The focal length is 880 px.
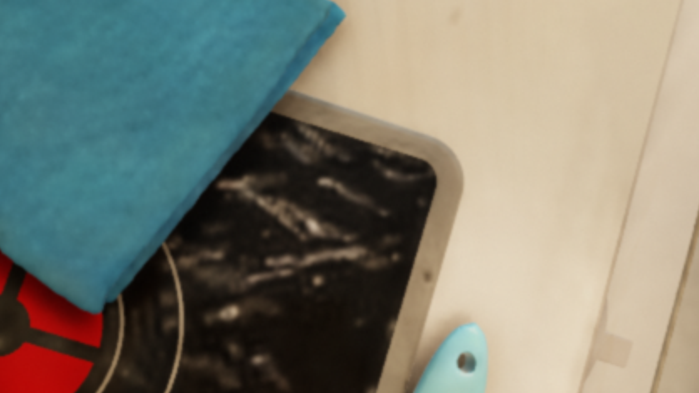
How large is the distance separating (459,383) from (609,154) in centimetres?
7.9

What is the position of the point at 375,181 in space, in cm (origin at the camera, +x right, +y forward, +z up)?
(0.7, 23.7, 0.4)

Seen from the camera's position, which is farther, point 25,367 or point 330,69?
point 330,69

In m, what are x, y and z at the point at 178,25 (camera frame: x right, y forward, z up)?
(-0.044, 0.229, 0.044)

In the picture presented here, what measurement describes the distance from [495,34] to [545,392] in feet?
0.33

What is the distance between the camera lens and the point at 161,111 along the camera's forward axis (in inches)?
8.89

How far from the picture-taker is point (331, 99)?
0.24 metres

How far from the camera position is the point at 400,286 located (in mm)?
234

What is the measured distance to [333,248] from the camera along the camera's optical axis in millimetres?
234

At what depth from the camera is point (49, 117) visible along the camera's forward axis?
22.3 cm

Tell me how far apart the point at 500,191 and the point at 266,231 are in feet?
0.22

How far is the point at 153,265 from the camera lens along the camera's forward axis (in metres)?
0.23

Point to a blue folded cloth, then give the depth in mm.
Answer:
(15, 22), 225 mm

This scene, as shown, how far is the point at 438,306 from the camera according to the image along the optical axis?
0.24 metres

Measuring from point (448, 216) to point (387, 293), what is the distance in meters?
0.03

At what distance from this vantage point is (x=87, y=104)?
0.735ft
